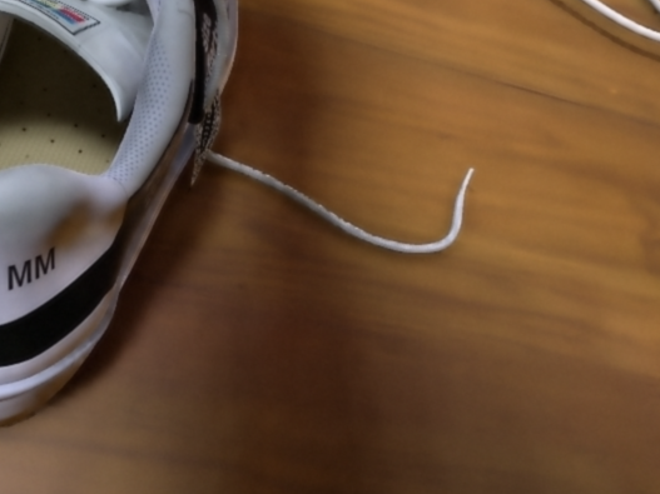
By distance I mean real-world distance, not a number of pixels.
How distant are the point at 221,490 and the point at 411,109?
23.7 centimetres

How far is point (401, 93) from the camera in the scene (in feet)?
1.351

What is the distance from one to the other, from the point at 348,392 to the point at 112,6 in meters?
0.172

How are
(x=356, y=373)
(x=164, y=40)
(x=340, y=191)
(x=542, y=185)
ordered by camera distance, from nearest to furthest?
(x=164, y=40), (x=356, y=373), (x=340, y=191), (x=542, y=185)

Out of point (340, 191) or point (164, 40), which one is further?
point (340, 191)

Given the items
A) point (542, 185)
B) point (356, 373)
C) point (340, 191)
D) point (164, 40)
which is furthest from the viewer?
point (542, 185)

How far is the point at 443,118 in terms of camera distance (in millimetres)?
415

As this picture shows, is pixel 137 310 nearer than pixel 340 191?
Yes

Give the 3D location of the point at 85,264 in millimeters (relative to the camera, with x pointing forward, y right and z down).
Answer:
(202, -70, 5)

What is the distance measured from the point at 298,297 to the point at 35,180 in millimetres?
161

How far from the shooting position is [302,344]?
0.300 m

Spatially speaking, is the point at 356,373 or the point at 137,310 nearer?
the point at 137,310

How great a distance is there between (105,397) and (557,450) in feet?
0.637

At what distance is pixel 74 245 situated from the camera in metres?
0.192

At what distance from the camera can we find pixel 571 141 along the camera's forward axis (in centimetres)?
44.8

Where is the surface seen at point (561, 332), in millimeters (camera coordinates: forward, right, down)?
(363, 108, 41)

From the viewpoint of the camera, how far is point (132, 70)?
0.770 ft

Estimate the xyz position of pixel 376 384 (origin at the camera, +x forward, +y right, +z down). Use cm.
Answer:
(30.4, 1.8, 5.7)

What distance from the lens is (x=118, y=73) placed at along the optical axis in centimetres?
22.3

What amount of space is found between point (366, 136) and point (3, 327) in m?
0.234

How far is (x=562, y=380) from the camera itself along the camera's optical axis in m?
0.347

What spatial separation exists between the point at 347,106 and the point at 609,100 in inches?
7.48

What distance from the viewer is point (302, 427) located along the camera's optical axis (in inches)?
11.02
